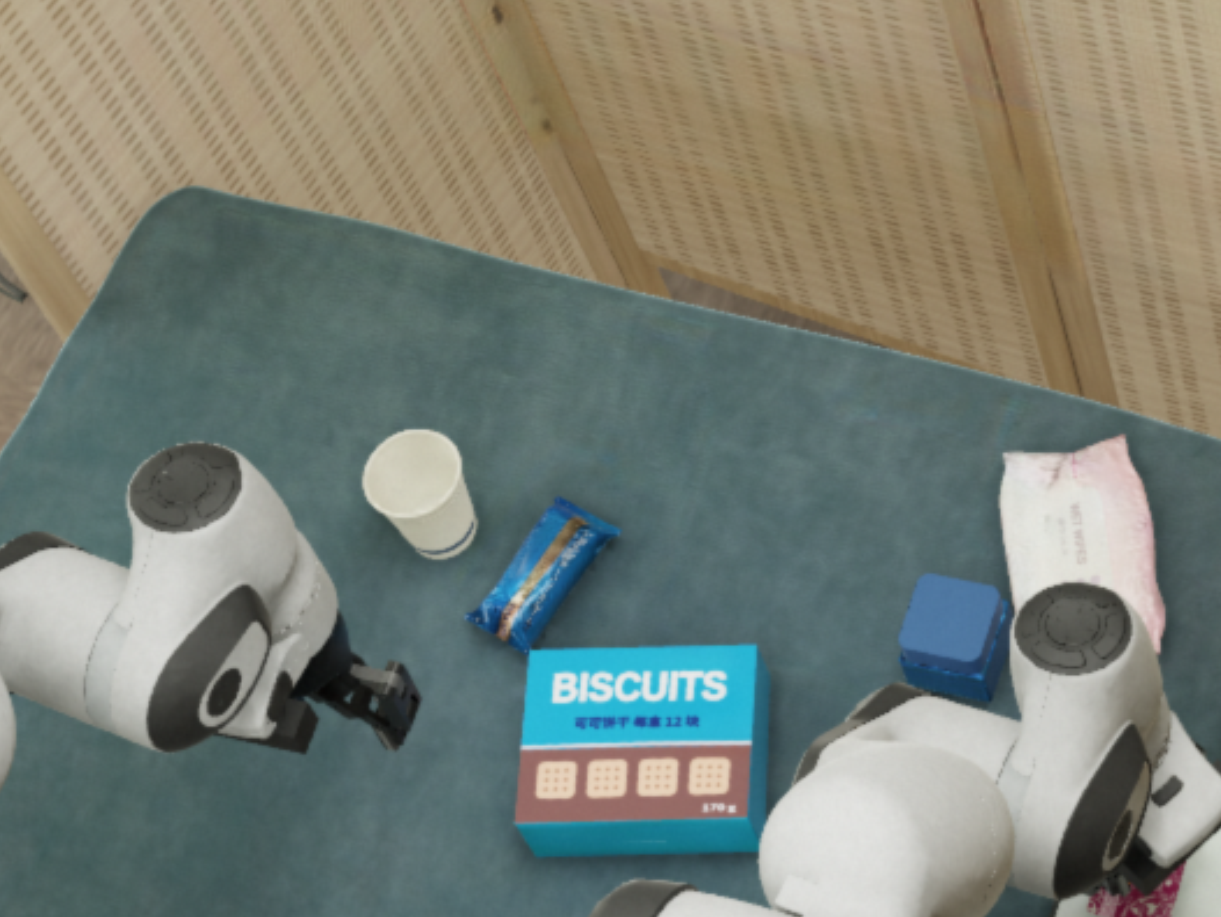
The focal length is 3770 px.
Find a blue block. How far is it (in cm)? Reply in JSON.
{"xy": [934, 655], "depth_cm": 257.0}
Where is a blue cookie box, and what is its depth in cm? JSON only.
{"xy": [692, 713], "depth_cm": 259.7}
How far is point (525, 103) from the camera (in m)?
3.377
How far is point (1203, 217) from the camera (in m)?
3.046
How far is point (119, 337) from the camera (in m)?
2.932
